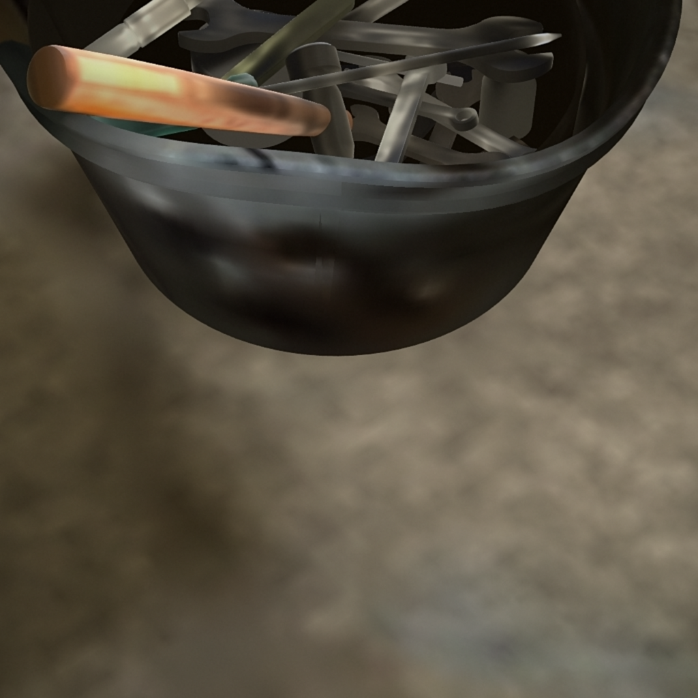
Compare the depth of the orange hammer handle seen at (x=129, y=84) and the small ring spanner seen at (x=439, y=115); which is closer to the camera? The orange hammer handle
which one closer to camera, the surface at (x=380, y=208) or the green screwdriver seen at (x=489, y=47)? The surface at (x=380, y=208)
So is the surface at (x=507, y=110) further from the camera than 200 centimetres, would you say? No
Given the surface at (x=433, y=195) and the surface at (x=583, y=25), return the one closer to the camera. The surface at (x=433, y=195)
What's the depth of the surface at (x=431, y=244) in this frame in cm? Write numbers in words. Eighty-three centimetres
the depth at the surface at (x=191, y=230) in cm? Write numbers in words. Eighty-four centimetres
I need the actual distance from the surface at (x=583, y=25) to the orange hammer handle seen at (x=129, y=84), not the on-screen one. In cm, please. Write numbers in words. Twenty-six centimetres
